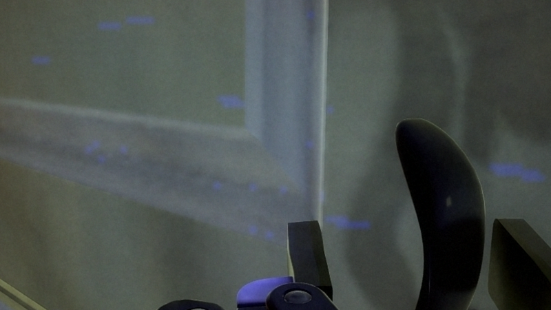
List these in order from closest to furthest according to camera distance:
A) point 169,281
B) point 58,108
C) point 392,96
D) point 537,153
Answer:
point 537,153 < point 392,96 < point 169,281 < point 58,108

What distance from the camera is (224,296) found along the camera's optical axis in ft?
1.018

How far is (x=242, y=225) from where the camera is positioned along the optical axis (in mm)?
299

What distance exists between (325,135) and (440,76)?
5.5 centimetres

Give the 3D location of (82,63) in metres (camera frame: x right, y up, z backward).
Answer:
(-0.117, 0.055, -0.394)

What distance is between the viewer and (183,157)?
1.116 feet

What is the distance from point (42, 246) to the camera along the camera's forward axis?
46.0 cm

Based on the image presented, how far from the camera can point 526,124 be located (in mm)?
195

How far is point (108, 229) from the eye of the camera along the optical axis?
38.7 cm

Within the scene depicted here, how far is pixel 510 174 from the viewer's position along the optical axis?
0.200 metres

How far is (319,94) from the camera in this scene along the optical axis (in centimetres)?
26.4

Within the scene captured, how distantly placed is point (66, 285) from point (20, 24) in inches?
7.26

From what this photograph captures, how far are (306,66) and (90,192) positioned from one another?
0.189 metres

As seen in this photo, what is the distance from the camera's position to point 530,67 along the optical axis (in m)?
0.193

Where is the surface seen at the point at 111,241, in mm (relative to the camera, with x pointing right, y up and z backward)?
(-97, -51, -386)

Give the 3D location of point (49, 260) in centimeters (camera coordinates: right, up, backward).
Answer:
(-15.8, -7.4, -45.4)

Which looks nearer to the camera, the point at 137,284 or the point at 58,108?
the point at 137,284

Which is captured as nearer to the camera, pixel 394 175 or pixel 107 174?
pixel 394 175

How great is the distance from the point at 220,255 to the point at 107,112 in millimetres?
123

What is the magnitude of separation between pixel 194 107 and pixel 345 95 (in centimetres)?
9.6

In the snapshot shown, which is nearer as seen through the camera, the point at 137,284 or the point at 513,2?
the point at 513,2

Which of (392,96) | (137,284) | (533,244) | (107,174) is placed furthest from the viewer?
(107,174)

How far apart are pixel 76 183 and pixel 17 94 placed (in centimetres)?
10.4
